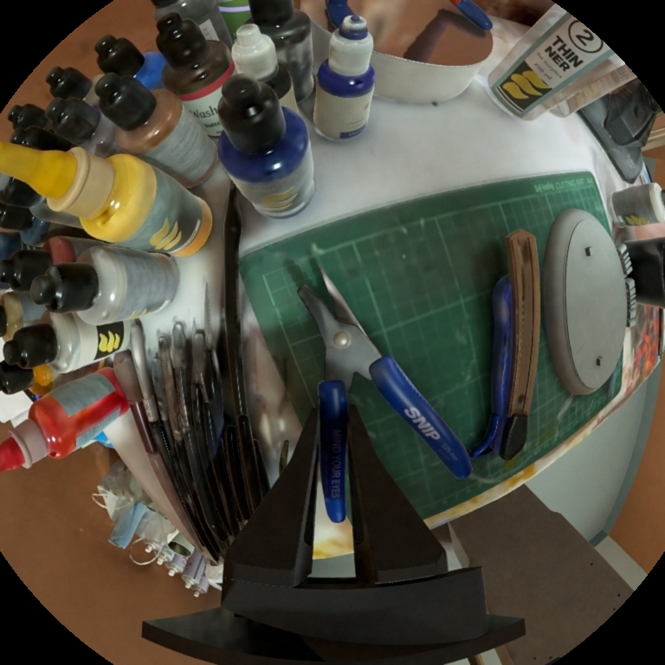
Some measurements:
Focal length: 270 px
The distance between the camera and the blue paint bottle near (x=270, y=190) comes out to 3.6 inches.
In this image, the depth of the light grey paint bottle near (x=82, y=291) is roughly 2.7 inches.
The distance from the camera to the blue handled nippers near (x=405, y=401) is 4.7 inches.
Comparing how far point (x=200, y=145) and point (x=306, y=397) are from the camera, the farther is point (x=306, y=397).
